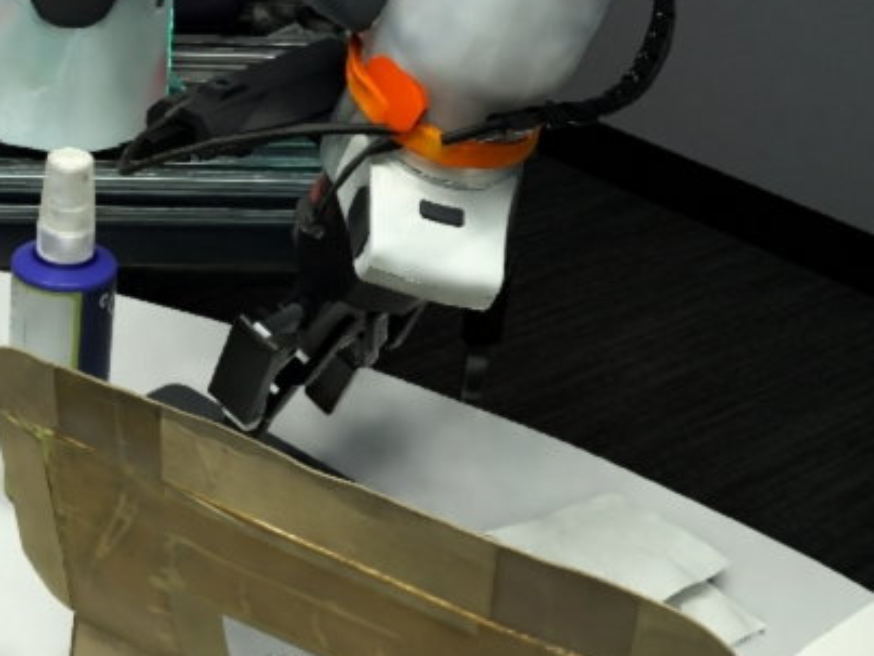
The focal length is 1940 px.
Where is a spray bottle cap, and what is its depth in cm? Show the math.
Pixel: (76, 202)
Endpoints: (67, 147), (67, 235)
Apparent size = 235 − 147 = 88 px
Real size ≈ 4.1 cm
Depth = focal length × real size ÷ apparent size = 1940 × 4.1 ÷ 88 = 90.4 cm
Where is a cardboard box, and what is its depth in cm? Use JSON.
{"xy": [187, 602], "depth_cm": 78.1}
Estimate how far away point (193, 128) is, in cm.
88.7
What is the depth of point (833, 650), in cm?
71.0
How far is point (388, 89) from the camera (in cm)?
84.4
